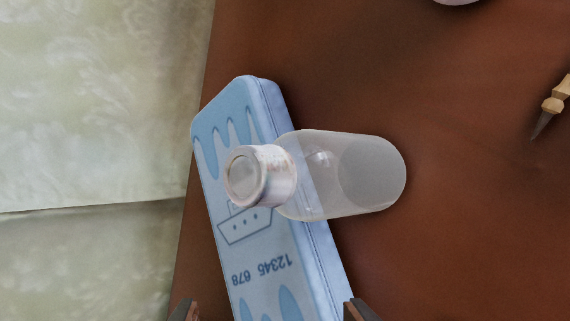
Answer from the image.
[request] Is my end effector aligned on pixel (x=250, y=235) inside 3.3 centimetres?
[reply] yes
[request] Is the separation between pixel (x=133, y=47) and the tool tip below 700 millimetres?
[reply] yes
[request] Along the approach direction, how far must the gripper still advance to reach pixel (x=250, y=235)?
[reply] 3.8 inches
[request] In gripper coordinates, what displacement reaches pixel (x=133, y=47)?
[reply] left by 4.5 inches, up by 6.7 inches, forward by 7.5 inches
